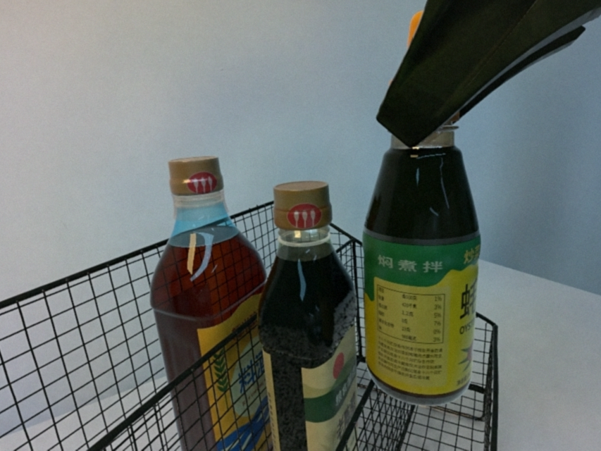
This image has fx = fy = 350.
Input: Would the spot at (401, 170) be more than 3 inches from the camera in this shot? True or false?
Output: true
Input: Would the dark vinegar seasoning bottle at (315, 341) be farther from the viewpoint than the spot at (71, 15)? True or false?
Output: false
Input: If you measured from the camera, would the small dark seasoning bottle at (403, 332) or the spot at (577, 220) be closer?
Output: Should be the small dark seasoning bottle at (403, 332).
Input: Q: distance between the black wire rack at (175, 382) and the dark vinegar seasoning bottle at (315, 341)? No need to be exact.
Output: I'd say 3 inches.
